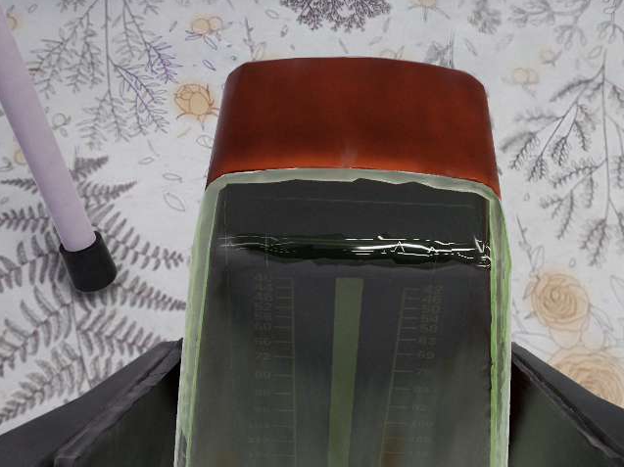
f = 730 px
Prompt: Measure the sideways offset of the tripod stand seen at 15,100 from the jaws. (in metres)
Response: Left: 0.117 metres.

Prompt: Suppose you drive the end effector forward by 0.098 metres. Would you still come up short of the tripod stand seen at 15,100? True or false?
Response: True.

